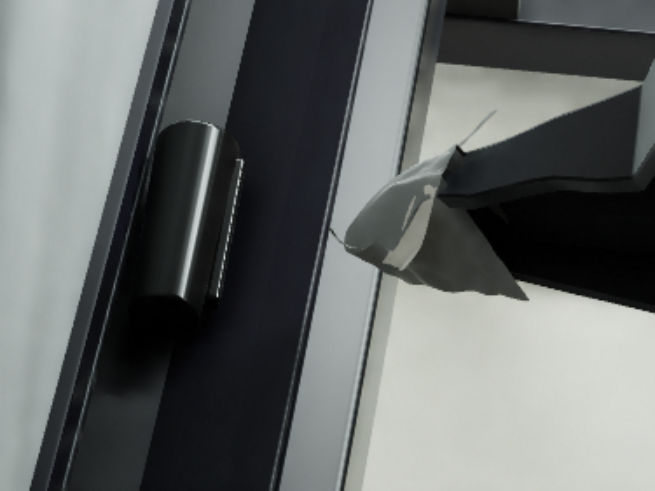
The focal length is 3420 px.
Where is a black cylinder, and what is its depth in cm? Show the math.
Location: (193, 172)
Edge pixels: (143, 223), (232, 238)
Apparent span = sqrt((232 - 143)^2 + (238 - 223)^2) = 90 px
Actual span: about 1.5 cm
Depth = focal length * actual span / apparent span = 3420 * 1.5 / 90 = 57.0 cm
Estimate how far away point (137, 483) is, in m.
0.54
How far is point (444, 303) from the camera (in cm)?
141.9
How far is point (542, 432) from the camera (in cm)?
137.4
